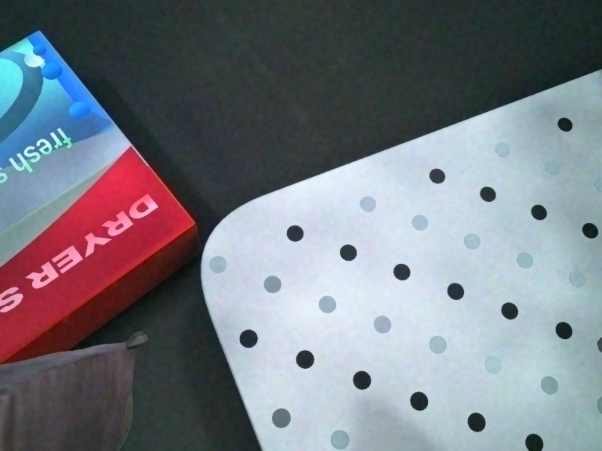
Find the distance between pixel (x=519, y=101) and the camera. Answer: 19.3 cm.
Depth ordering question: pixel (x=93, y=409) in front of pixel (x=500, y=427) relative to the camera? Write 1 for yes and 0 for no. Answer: 1
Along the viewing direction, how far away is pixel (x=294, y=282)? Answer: 16.8 cm.
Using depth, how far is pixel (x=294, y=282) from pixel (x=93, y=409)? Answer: 10.8 cm.
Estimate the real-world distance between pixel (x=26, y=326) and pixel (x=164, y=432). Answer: 5.1 cm.
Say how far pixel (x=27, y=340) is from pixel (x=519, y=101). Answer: 15.9 cm.
